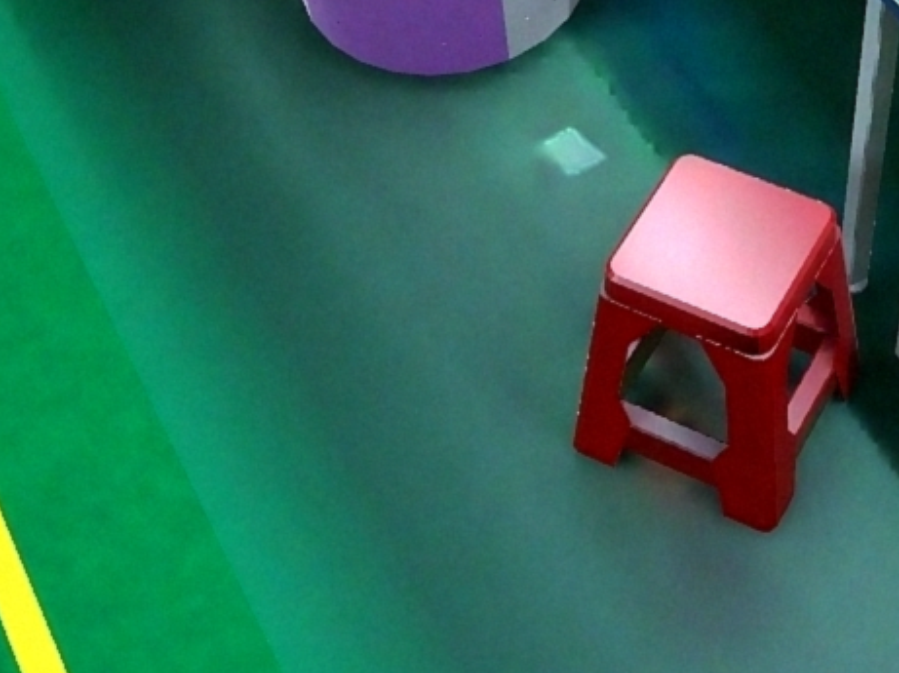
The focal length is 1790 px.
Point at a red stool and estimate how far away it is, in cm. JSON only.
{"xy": [726, 258], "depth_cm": 255.5}
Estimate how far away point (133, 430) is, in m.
2.97
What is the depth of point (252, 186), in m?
3.24
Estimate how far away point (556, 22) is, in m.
3.35
